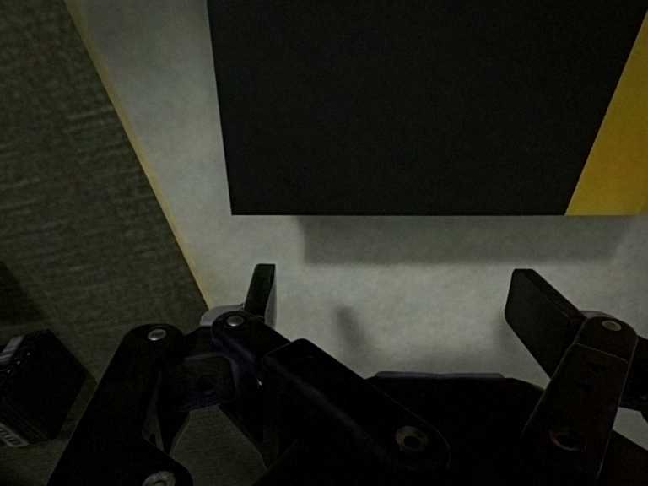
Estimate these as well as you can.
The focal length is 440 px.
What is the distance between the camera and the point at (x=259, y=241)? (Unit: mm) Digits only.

221

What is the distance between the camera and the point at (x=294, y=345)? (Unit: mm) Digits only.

96

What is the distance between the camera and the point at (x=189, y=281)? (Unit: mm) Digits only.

814

